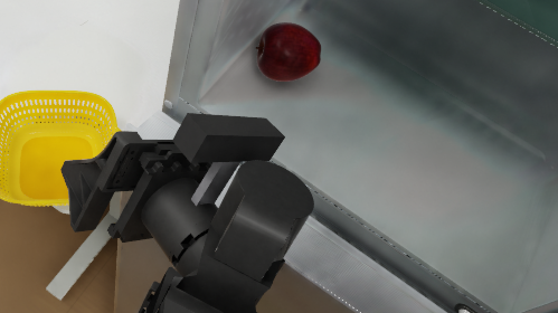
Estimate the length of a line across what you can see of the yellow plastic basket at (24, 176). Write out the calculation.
True size ≈ 21.1 cm
Edges: (1, 198), (77, 90)
Size in the image = √((77 - 1)² + (198 - 90)²) = 132 px
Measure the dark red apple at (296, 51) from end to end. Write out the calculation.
True size ≈ 7.5 cm
Edges: (257, 51), (320, 51)
Size in the image = 320 - 257 = 63 px
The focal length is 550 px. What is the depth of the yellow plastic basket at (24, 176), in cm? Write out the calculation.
Depth = focal length × true size / size in the image = 550 × 21.1 / 132 = 87.9 cm
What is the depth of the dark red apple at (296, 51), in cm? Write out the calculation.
Depth = focal length × true size / size in the image = 550 × 7.5 / 63 = 65.5 cm
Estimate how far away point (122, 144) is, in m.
0.41
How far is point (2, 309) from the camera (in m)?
1.52
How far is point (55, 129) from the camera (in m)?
0.95
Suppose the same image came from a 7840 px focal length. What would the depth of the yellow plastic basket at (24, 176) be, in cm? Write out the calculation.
Depth = focal length × true size / size in the image = 7840 × 21.1 / 132 = 1253.2 cm
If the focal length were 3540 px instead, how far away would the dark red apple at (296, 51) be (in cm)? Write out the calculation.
Depth = focal length × true size / size in the image = 3540 × 7.5 / 63 = 421.4 cm
